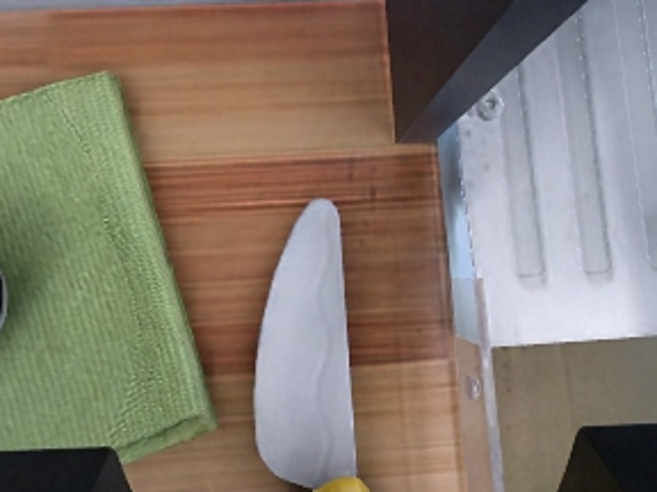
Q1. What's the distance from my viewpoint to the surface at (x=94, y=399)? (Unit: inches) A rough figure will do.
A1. The camera is 6 inches from the surface at (x=94, y=399).

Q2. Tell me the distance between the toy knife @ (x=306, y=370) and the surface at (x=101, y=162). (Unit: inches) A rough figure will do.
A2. Looks like 3 inches.

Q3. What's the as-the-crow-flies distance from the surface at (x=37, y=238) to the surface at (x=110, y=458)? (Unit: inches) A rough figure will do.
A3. About 5 inches apart.

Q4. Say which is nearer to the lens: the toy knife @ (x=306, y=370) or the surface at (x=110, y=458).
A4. the surface at (x=110, y=458)

